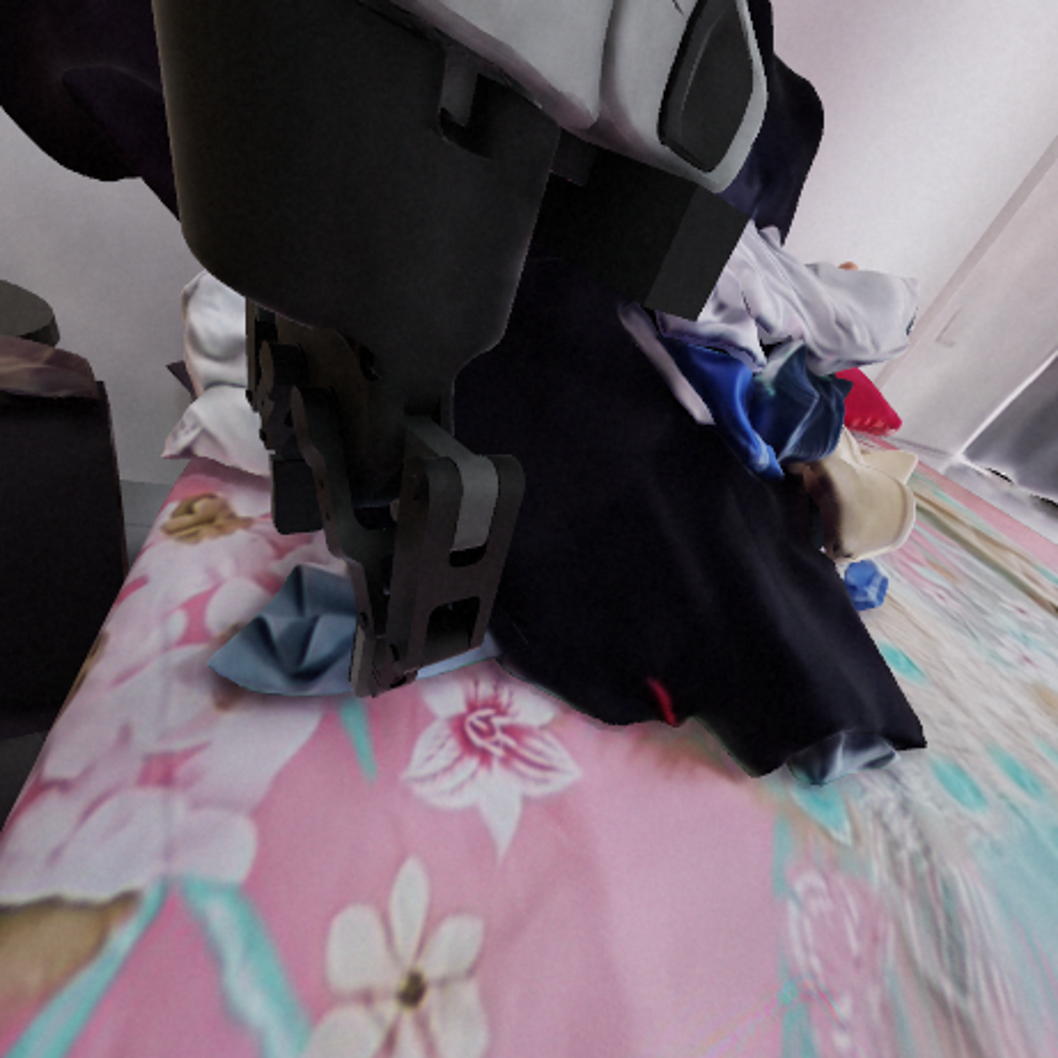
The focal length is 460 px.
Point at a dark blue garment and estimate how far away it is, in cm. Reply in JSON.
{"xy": [813, 428], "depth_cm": 33.0}
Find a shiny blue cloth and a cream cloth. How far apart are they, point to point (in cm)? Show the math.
Shiny blue cloth: at (724, 386), depth ≈ 28.2 cm
Cream cloth: at (877, 510), depth ≈ 34.8 cm
Gap in the image plane ≈ 15.8 cm
Depth gap = 34.8 - 28.2 = 6.6 cm
Straight-line distance = √(gap in the image plane² + depth gap²) = √(15.8² + 6.6²) = 17.1 cm
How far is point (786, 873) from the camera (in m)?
0.204
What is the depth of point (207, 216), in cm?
8.5
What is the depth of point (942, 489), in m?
0.820
